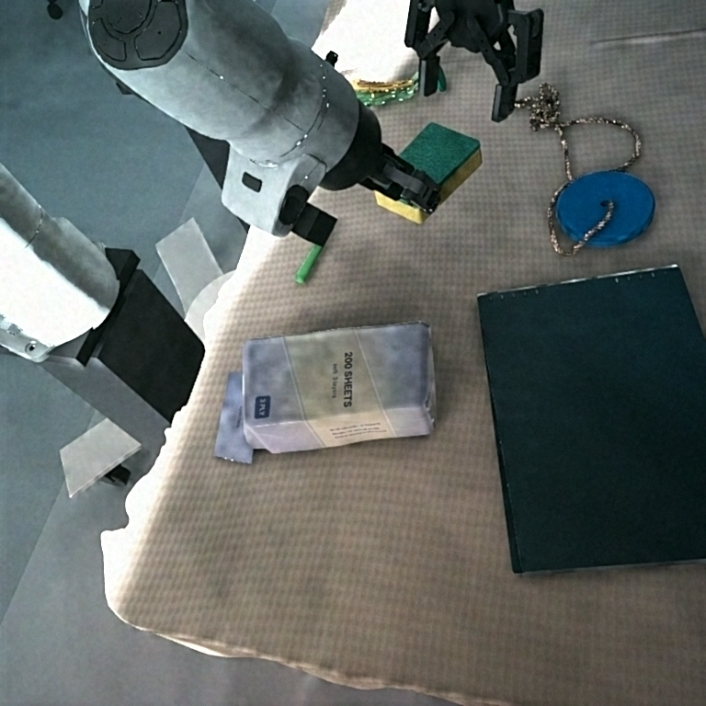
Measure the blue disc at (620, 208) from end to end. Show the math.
Actual size ≈ 10.5 cm
Endpoints: (556, 208), (655, 208)
Size in pixels = 655 − 556 = 99 px
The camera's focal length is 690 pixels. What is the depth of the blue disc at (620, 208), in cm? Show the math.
Distance = focal length × actual size / size in pixels = 690 × 10.5 / 99 = 73.2 cm
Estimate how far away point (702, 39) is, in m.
0.886
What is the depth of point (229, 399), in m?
0.780
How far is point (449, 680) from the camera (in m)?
0.585
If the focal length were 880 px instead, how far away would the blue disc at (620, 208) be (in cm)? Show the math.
Distance = focal length × actual size / size in pixels = 880 × 10.5 / 99 = 93.3 cm
